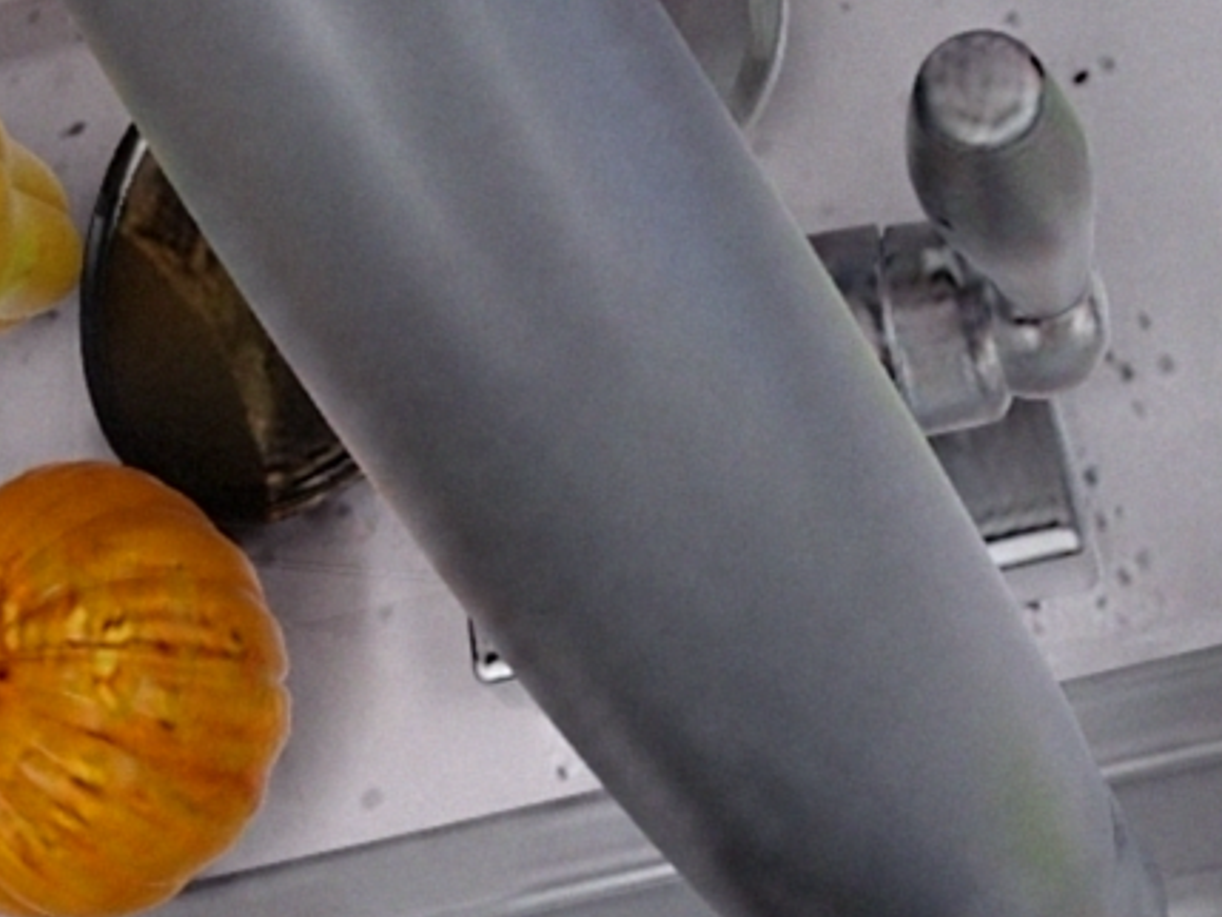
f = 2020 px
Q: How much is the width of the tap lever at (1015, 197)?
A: 20 mm
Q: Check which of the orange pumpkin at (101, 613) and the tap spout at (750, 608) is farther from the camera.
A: the orange pumpkin
